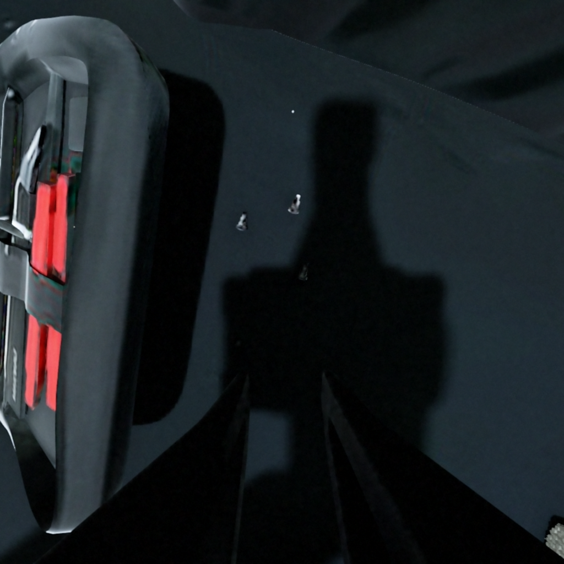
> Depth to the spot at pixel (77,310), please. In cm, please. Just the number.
8.8
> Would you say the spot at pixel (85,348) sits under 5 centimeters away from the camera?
no
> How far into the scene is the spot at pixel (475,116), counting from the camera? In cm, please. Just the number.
14.1
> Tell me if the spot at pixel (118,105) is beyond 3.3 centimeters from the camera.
yes
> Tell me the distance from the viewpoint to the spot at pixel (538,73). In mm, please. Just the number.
122
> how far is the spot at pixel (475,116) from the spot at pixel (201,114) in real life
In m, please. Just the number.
0.126
